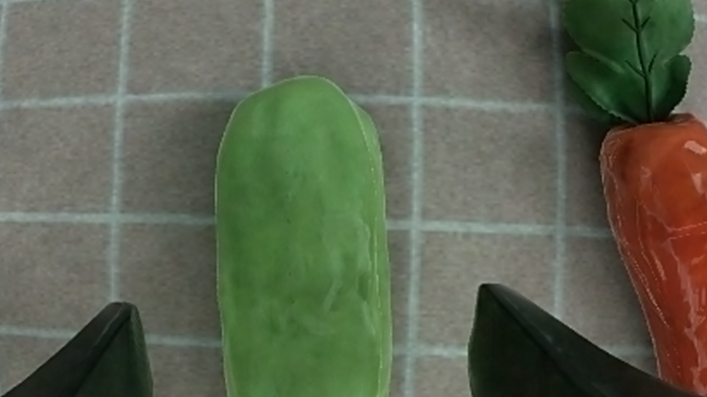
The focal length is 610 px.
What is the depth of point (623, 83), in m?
0.155
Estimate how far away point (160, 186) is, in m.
0.189
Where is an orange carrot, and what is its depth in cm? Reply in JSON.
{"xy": [671, 255], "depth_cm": 14.9}
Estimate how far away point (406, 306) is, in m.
0.185
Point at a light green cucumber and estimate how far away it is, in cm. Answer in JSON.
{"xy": [329, 305], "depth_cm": 14.2}
